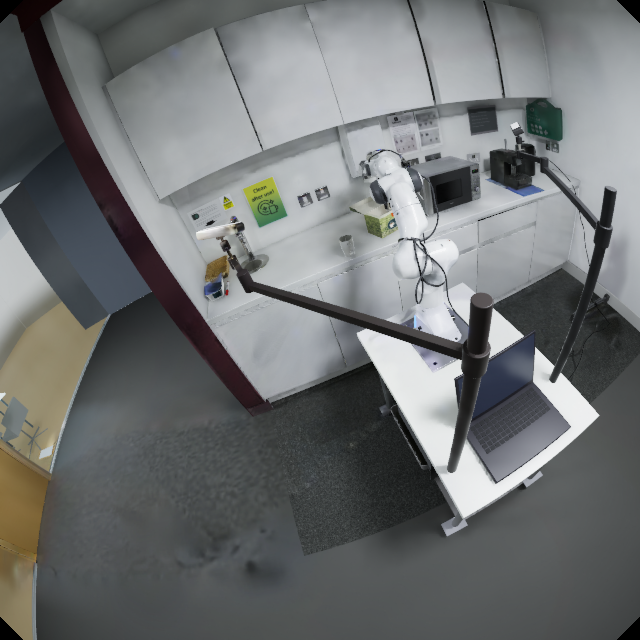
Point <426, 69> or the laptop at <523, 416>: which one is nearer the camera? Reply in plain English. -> the laptop at <523, 416>
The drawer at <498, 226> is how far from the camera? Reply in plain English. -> Its depth is about 164.8 cm.
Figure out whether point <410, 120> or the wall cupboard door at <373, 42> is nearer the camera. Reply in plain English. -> Looks like the wall cupboard door at <373, 42>.
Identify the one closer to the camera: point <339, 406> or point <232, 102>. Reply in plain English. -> The nearer one is point <232, 102>.
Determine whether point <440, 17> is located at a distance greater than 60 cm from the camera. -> Yes
